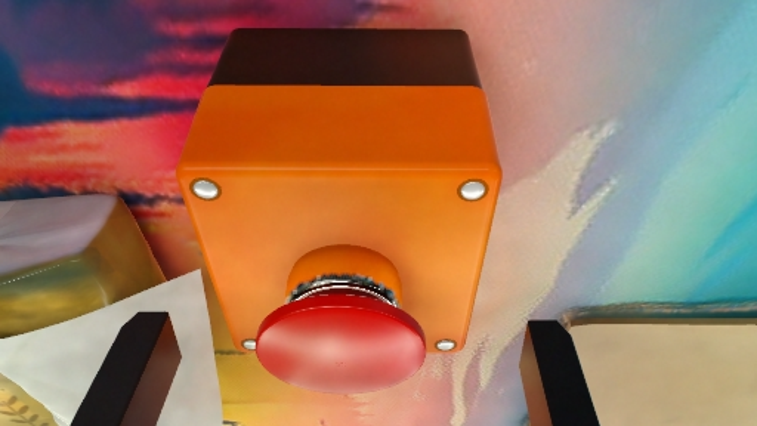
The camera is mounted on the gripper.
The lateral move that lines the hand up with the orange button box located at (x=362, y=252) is 0.4 cm right.
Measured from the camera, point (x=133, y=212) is 21.6 cm away.
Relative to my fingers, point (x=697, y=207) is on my right.
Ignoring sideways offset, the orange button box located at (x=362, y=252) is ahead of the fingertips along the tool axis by 1.1 cm.
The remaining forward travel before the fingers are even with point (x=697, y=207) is 8.5 cm.
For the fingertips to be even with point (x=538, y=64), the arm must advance 7.2 cm.
